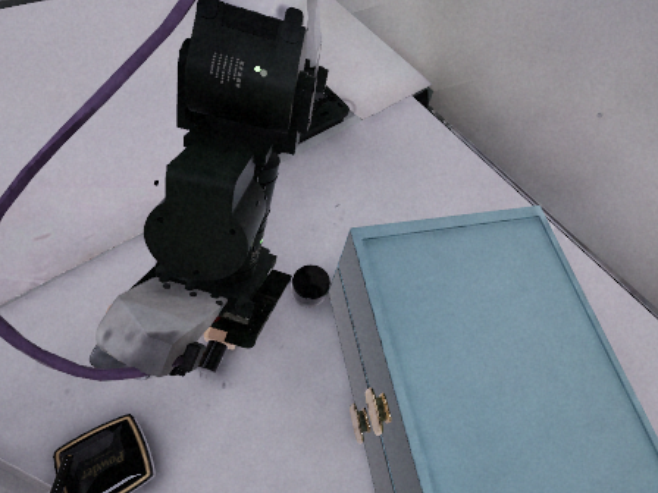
Question: What's the distance from my viewpoint to point (444, 344), in millimeters?
Answer: 376 millimetres

Question: In this photo, does the black square compact at (97, 452) lie less than 180 millimetres from the point the shot was taken from?
Answer: no

Question: Which is at less depth: point (485, 332) or point (370, 487)?
Answer: point (485, 332)

Question: What's the z-distance of point (599, 55) from the camera, in millimeters?
Answer: 516 millimetres

